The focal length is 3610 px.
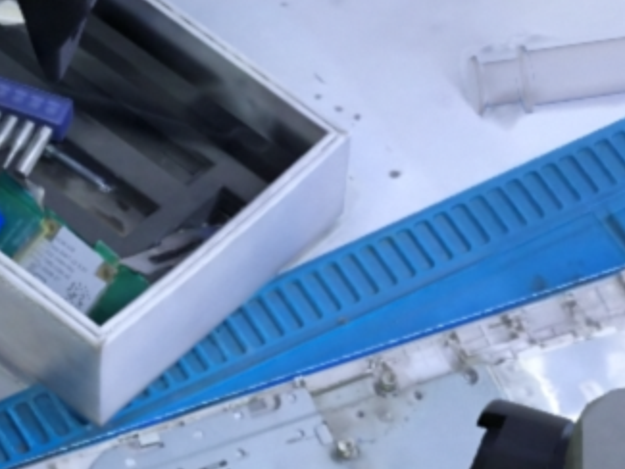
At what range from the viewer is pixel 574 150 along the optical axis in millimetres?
1097

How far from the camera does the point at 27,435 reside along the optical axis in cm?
102.8

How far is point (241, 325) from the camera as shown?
1.056m

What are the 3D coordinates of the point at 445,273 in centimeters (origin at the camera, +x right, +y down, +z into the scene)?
(3.9, 1.2, 106.8)

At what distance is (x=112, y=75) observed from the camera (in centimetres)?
108.4

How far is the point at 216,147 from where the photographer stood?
1069mm

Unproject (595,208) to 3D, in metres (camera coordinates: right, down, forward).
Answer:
(0.085, -0.008, 1.082)

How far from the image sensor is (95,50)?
3.597ft

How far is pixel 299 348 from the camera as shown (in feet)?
3.445

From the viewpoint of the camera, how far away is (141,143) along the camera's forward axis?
108.1cm

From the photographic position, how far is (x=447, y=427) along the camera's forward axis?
102.9 centimetres

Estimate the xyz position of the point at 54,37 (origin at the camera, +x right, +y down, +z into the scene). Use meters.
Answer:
(-0.071, -0.054, 0.992)

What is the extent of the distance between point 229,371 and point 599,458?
44.1 cm
